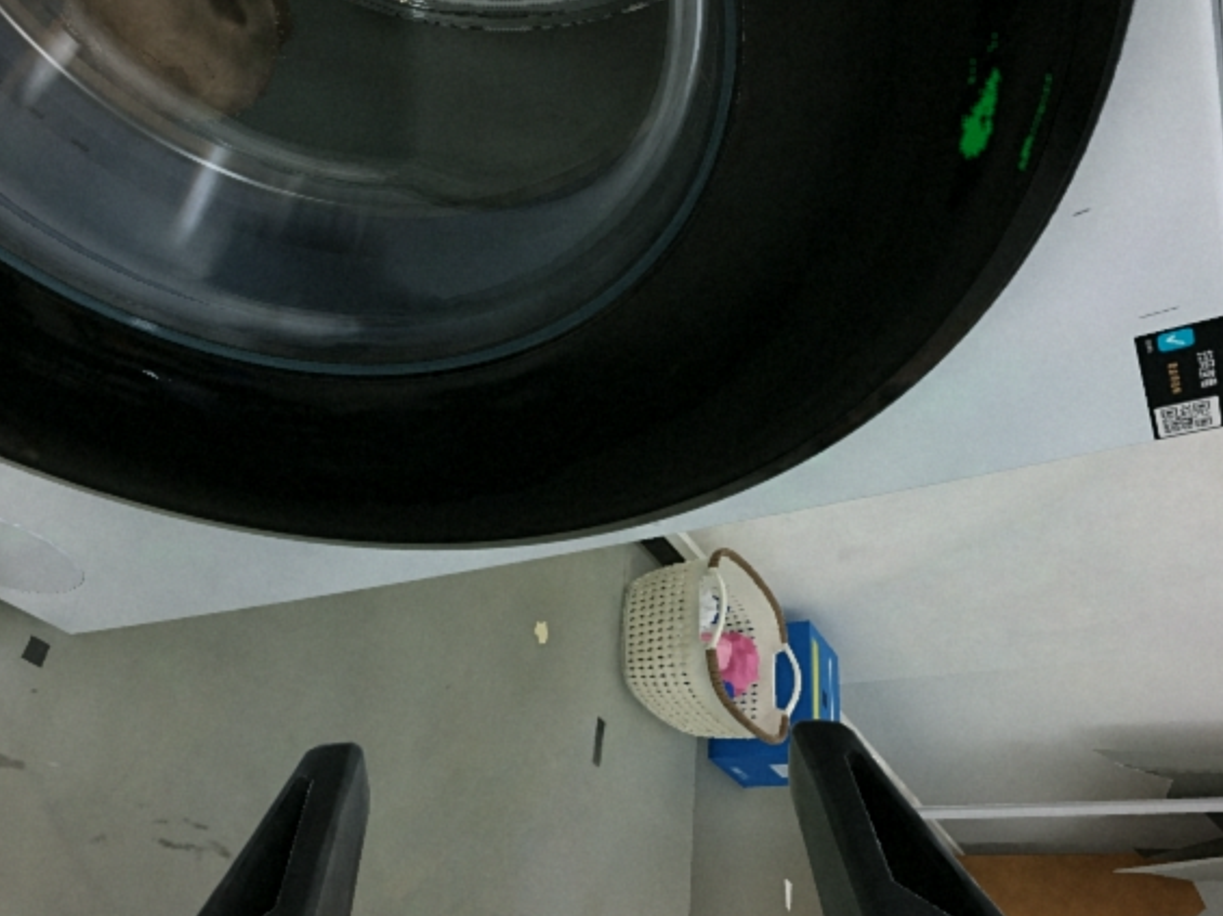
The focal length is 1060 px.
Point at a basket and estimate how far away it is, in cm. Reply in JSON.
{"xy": [741, 579], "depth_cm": 160.0}
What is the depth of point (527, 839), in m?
1.21
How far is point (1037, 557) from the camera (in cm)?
155.1
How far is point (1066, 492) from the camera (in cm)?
140.4
